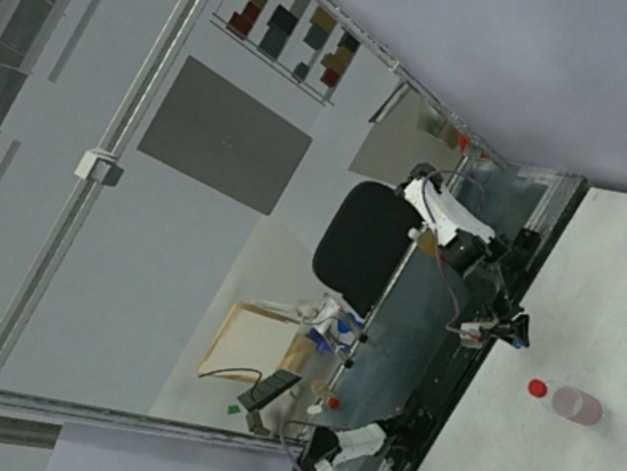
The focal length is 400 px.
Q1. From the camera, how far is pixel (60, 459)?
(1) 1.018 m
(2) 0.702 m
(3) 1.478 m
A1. 1

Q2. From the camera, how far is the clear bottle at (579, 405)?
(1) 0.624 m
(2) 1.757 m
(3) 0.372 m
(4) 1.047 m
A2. 1

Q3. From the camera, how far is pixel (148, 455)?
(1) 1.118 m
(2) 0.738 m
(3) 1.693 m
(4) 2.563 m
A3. 1

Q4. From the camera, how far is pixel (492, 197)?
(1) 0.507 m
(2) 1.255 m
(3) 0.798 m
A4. 2

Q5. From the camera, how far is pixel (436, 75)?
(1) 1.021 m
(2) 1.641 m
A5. 1

